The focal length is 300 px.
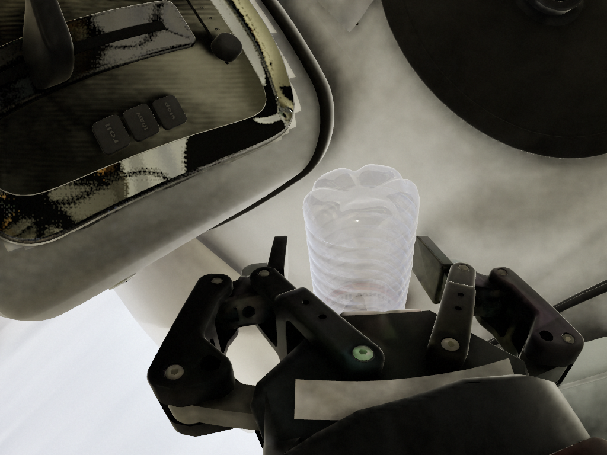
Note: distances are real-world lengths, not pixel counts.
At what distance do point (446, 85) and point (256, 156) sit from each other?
0.282 feet

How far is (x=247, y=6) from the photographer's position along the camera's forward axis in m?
0.117

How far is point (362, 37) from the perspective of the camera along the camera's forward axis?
133 mm

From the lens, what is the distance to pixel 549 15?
0.066 meters

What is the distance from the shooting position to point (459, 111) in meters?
0.112

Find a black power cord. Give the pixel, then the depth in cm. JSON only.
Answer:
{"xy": [579, 299], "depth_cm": 10.0}

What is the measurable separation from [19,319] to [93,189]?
0.056 metres

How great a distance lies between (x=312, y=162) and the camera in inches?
6.39

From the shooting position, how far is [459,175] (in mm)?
145

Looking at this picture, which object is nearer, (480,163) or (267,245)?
(480,163)

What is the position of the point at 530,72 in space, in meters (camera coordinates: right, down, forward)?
(0.089, -0.061, 0.085)

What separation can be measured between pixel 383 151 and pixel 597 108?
0.116 metres

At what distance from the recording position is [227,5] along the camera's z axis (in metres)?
0.117

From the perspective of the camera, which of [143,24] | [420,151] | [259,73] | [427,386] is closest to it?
[427,386]

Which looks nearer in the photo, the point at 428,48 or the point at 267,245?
the point at 428,48

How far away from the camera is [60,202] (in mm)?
67

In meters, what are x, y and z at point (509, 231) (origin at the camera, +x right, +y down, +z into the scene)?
(0.115, 0.002, 0.142)
